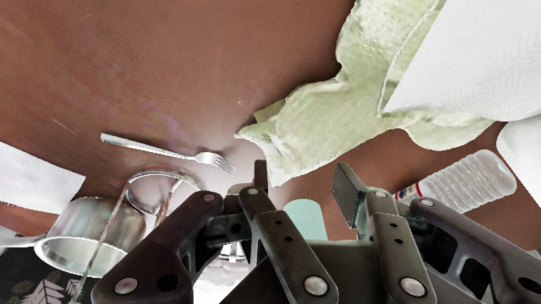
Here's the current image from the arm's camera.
<question>Can you see whether the metal paper towel holder @ (160, 212) or the point at (239, 209) is farther from the camera?
Options: the point at (239, 209) | the metal paper towel holder @ (160, 212)</question>
<answer>the metal paper towel holder @ (160, 212)</answer>
<question>Depth-wise, the point at (51, 91) or the point at (149, 290): which comes first?
Options: the point at (149, 290) | the point at (51, 91)</question>
<answer>the point at (149, 290)</answer>
<question>How far back is the point at (126, 221) relative to the point at (316, 6), as seen by the camera?
Options: 15.5 inches | 54.9 inches | 29.2 inches | 8.2 inches</question>
<answer>8.2 inches</answer>
<question>Need depth of the point at (349, 113) from the camera.
Options: 1.9 inches | 11.5 inches | 3.4 inches | 6.3 inches</question>
<answer>11.5 inches</answer>
<question>depth from camera for the point at (222, 232)
Options: 3.1 inches | 4.6 inches</question>
<answer>4.6 inches</answer>
<question>Report the point-to-point distance between the metal paper towel holder @ (160, 212) and the point at (149, 290).
Options: 32.0 inches | 16.6 inches | 61.5 inches | 118.3 inches</question>
<answer>16.6 inches</answer>
<question>how far is the point at (349, 113) from the point at (126, 221) in real life
Options: 4.5 inches | 15.8 inches | 8.4 inches</question>
<answer>15.8 inches</answer>
